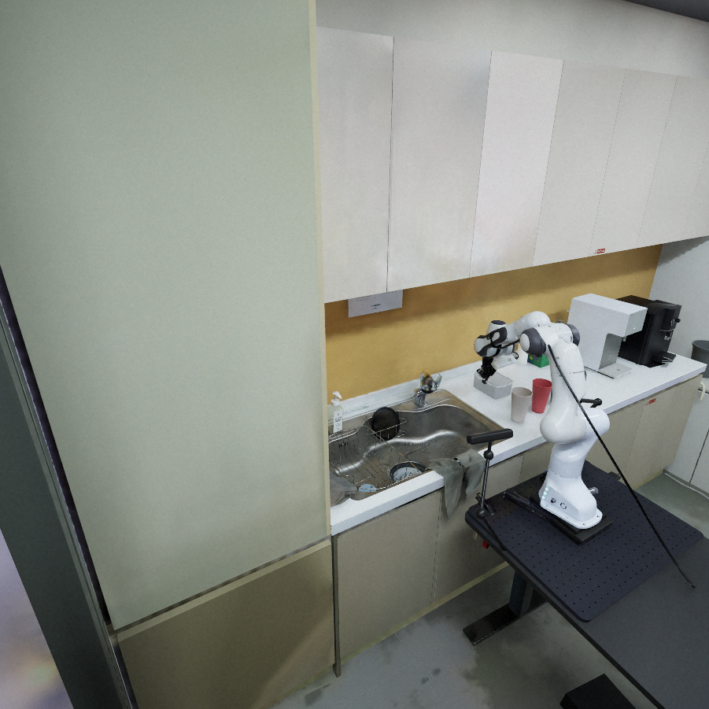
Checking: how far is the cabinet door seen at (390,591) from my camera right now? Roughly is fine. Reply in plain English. The cabinet door seen at (390,591) lies at roughly 6 ft from the camera.
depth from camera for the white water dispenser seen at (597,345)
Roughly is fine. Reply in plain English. The white water dispenser seen at (597,345) is at a depth of 8 ft.
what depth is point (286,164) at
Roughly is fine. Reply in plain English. From where the picture was taken, point (286,164) is about 3 ft away.
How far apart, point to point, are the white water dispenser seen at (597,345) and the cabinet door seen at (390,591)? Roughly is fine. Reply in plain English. In the real scene, the white water dispenser seen at (597,345) and the cabinet door seen at (390,591) are separated by 6 ft, point to point.
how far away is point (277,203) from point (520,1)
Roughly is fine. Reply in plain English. The direct distance between point (520,1) and point (277,203) works out to 4 ft.
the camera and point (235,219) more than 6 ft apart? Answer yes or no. No.
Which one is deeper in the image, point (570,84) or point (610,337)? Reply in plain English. From the camera's viewpoint, the farther of point (610,337) and point (570,84) is point (610,337).
